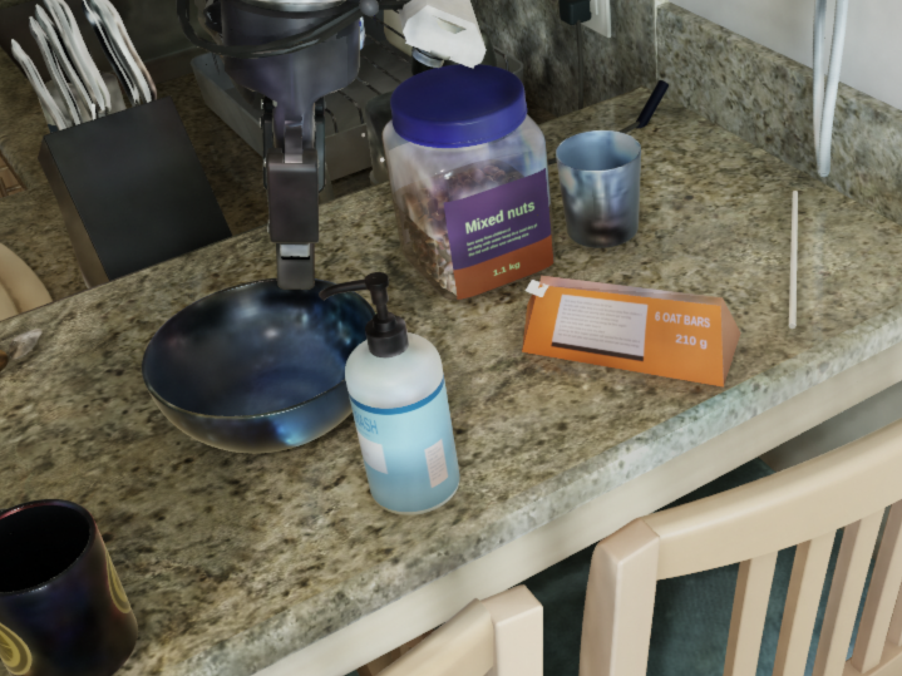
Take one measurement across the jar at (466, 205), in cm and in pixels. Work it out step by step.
Actual size ≈ 14.2 cm
Opposite edges: (395, 212), (550, 199)
Size in pixels = √((550 - 395)² + (212 - 199)²) = 156 px
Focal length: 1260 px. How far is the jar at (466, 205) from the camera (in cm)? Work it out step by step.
Distance from the camera = focal length × actual size / size in pixels = 1260 × 14.2 / 156 = 114.7 cm
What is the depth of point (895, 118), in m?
1.122
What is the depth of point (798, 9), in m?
1.196
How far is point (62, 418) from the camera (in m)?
1.029
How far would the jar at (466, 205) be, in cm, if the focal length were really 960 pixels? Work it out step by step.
Distance from the camera = focal length × actual size / size in pixels = 960 × 14.2 / 156 = 87.4 cm
